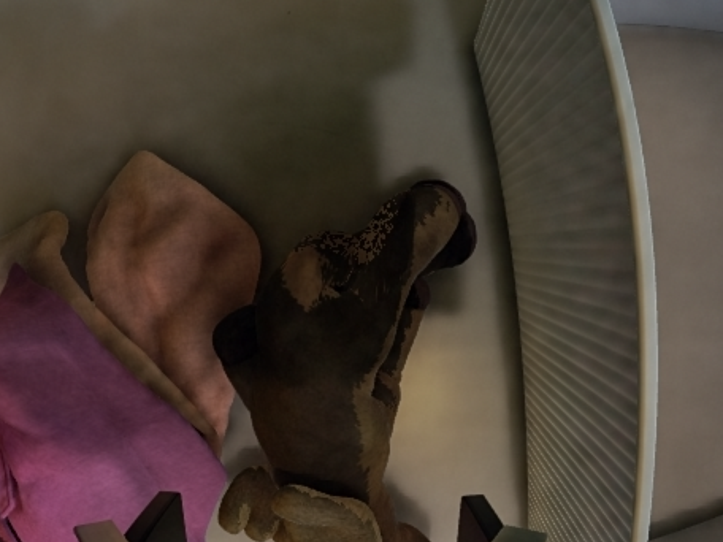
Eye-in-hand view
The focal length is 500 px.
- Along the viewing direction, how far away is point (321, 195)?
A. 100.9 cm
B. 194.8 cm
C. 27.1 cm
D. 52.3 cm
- C. 27.1 cm
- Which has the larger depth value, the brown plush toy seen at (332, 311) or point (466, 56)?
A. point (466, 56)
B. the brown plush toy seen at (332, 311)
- A. point (466, 56)
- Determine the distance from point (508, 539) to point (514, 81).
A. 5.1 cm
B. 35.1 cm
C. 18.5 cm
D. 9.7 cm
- C. 18.5 cm
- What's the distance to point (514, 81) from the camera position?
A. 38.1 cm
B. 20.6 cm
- B. 20.6 cm
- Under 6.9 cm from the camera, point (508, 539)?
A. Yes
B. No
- B. No
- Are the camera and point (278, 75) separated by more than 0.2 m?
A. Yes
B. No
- A. Yes
